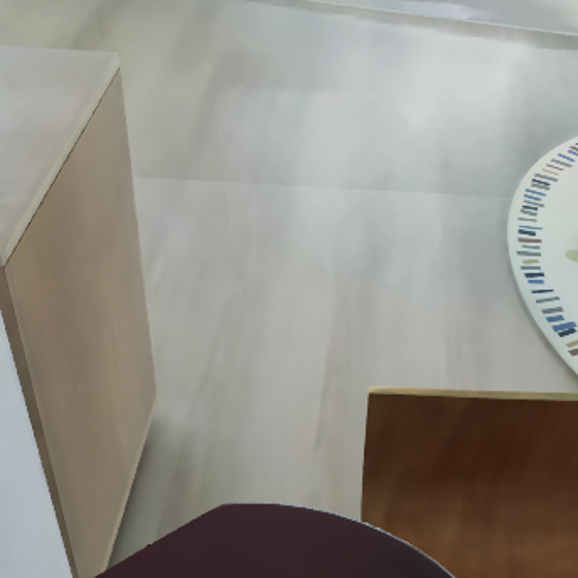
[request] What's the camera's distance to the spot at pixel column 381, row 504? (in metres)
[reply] Looks like 0.673 m.
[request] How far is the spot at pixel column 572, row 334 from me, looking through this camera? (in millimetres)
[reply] 1761 mm, roughly.
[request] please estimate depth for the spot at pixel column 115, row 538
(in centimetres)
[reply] Estimated at 136.5 cm.
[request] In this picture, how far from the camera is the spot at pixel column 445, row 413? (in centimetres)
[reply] Estimated at 62.8 cm.
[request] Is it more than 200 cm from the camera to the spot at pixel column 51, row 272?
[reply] no
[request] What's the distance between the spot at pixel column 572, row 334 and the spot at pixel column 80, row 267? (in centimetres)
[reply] Around 104.6 cm.
